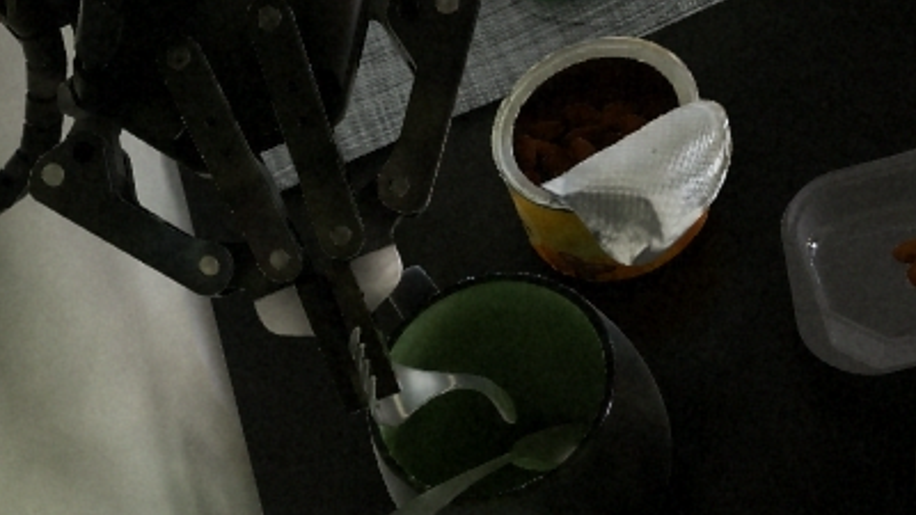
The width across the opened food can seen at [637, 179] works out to 8.8 cm.
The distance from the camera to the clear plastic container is 48.3 cm.
